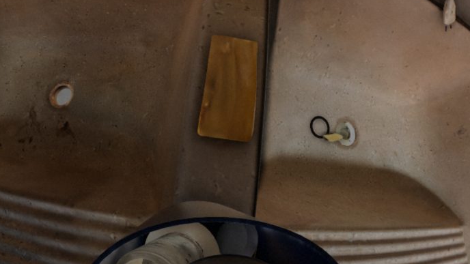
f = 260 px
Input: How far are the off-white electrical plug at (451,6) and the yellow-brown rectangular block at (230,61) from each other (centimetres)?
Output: 41.5 centimetres
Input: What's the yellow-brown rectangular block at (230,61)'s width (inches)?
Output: 1.7 inches
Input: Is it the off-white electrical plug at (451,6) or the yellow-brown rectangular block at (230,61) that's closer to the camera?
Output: the yellow-brown rectangular block
